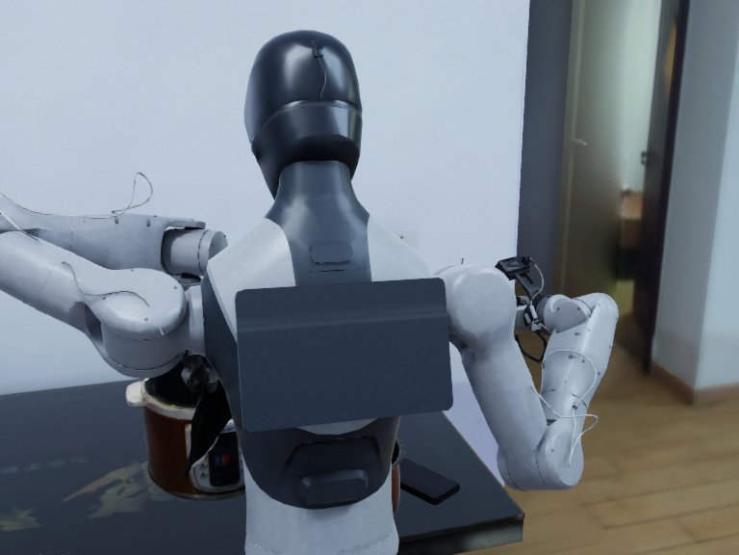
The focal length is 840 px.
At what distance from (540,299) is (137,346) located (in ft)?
2.657

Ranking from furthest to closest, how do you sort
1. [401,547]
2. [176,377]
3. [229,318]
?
[176,377] → [401,547] → [229,318]

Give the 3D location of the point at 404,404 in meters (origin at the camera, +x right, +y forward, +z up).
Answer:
(0.045, 1.066, -0.161)

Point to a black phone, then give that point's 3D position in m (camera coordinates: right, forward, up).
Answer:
(431, 487), at (0.125, 1.690, -0.423)

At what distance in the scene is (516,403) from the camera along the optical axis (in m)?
1.273

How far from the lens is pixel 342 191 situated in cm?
114.3

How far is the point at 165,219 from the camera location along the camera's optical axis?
1.330 meters

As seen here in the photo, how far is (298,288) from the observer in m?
1.034

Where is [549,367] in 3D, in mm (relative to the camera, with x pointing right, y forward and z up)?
(312, 1446, -155)

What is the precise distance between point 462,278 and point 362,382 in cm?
26.4

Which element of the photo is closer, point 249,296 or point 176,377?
point 249,296

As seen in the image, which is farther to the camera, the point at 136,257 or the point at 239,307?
the point at 136,257

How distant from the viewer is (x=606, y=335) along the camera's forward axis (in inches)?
57.55

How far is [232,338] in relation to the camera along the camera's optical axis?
1.090m

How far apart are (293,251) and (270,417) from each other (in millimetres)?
220

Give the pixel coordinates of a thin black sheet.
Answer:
(212, 409)

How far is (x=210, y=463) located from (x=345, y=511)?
498mm

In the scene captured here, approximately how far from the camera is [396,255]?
1151mm

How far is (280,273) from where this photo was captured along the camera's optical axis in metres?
1.087
